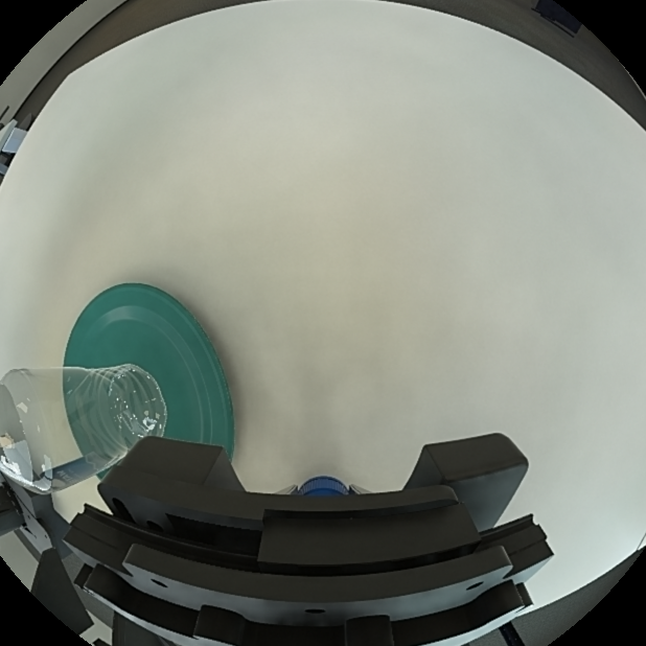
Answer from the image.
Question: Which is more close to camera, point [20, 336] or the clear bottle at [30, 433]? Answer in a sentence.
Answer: Point [20, 336] and the clear bottle at [30, 433] differ in depth, and the closer of them is the clear bottle at [30, 433].

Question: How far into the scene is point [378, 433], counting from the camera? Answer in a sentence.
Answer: The z-distance from the camera to point [378, 433] is 15.0cm.

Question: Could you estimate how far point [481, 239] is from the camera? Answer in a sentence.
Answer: The range from the camera to point [481, 239] is 15.5cm.

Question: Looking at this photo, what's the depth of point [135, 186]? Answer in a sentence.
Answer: Seen from the camera, point [135, 186] lies at a depth of 17.8cm.

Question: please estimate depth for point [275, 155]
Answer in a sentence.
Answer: The depth of point [275, 155] is 16.9cm.

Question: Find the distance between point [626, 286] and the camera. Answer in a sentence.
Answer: Seen from the camera, point [626, 286] lies at a depth of 14.1cm.

